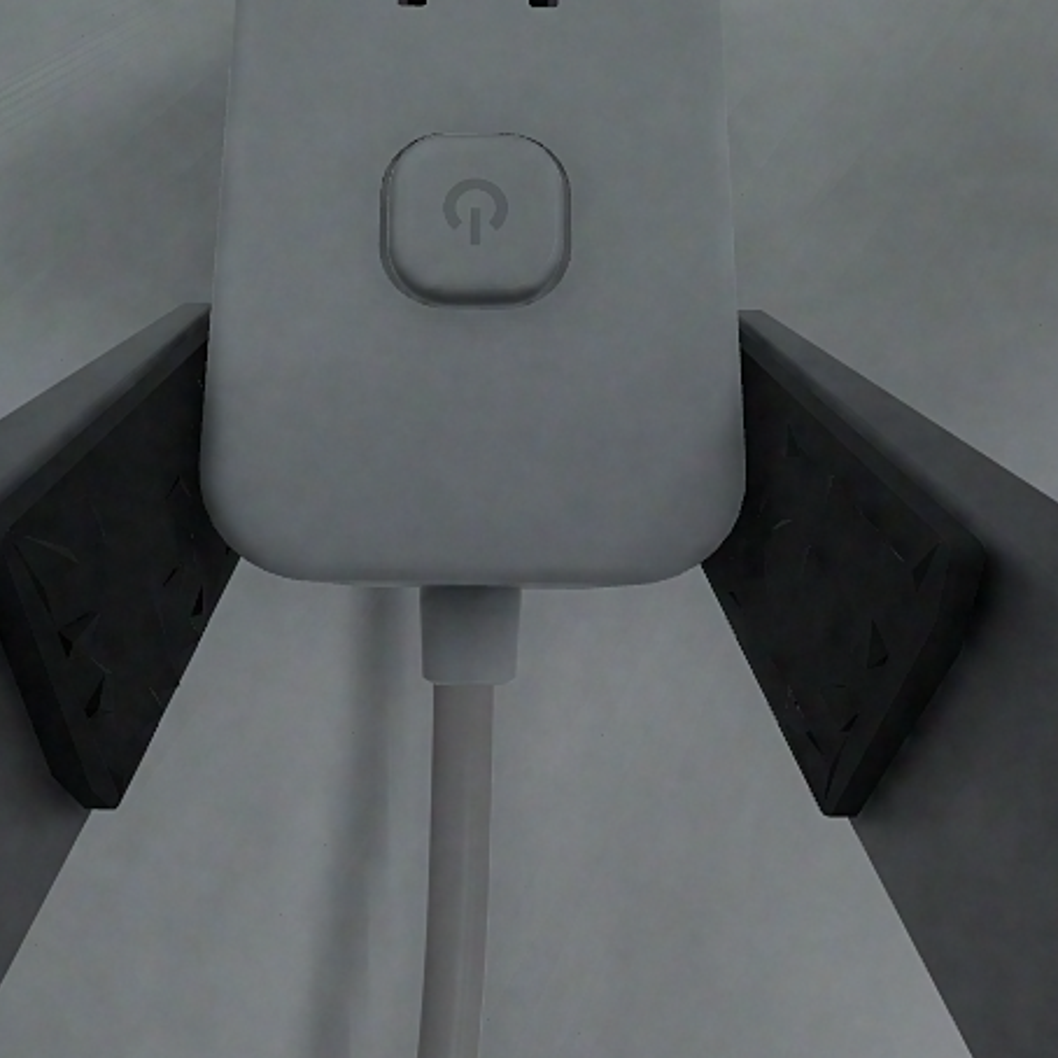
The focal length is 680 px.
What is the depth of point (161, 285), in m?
0.126
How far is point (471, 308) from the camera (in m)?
0.062
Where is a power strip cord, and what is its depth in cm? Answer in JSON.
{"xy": [462, 758], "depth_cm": 7.1}
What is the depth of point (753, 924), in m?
0.109
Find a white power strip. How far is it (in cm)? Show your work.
Pixel: (399, 231)
Opposite edges: (214, 259), (733, 259)
Size in the image = 733 - 214 = 519 px
True size ≈ 4.7 cm
Distance = focal length * true size / size in the image = 680 * 4.7 / 519 = 6.2 cm
